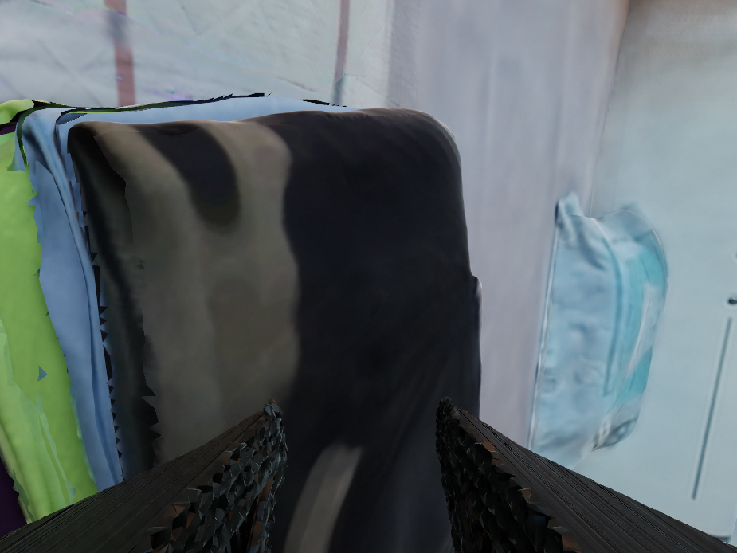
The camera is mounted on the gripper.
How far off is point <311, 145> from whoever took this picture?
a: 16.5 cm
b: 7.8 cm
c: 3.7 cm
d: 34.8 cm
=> a: 16.5 cm
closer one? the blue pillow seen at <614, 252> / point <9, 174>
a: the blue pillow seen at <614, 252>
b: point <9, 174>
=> b: point <9, 174>
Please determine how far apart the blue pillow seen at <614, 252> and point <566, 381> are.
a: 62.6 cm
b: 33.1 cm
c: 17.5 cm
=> b: 33.1 cm
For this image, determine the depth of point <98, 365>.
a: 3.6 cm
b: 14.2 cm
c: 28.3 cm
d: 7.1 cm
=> b: 14.2 cm
